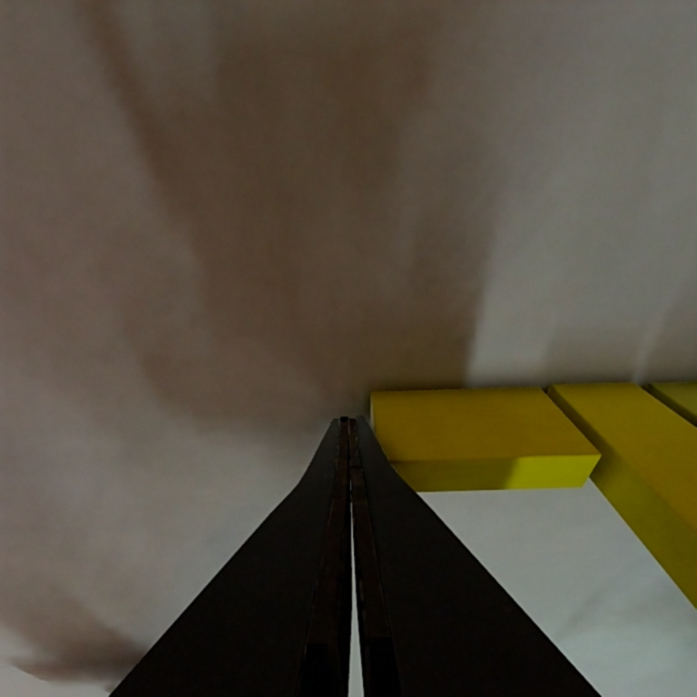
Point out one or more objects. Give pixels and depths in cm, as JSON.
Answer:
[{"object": "yellow block", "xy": [519, 441], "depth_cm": 8.1}]

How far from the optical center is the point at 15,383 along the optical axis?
0.10 metres

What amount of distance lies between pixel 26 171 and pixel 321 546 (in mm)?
104

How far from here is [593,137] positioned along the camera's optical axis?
6.6cm

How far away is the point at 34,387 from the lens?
100 mm

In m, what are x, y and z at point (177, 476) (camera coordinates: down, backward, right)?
(0.056, -0.126, -0.074)

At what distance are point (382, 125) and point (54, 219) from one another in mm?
84

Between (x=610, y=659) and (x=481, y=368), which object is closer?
(x=481, y=368)

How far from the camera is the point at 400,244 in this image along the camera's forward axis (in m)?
0.08

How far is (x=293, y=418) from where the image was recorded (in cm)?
10.9

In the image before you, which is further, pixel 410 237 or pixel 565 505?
pixel 565 505

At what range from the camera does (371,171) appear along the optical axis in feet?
0.23

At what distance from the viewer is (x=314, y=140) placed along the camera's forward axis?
66mm

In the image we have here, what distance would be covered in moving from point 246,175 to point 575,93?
0.07m

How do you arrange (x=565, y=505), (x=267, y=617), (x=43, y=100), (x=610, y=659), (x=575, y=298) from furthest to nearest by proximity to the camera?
(x=610, y=659)
(x=565, y=505)
(x=575, y=298)
(x=43, y=100)
(x=267, y=617)

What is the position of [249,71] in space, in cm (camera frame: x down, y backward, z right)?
(-5.7, -6.0, -2.0)

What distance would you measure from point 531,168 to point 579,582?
24.2cm

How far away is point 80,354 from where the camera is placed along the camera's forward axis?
94 mm
